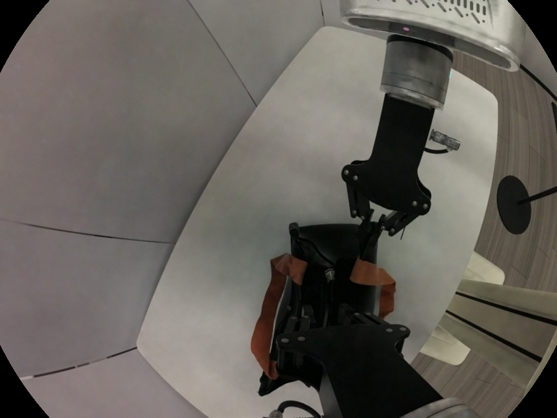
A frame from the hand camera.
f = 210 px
farther one between the spot at column 312, row 232 and the spot at column 167, row 280: The spot at column 167, row 280.
the spot at column 484, row 329 depth value: 312 mm.
real distance the spot at column 272, row 211 to the spot at column 266, row 193: 41 mm.
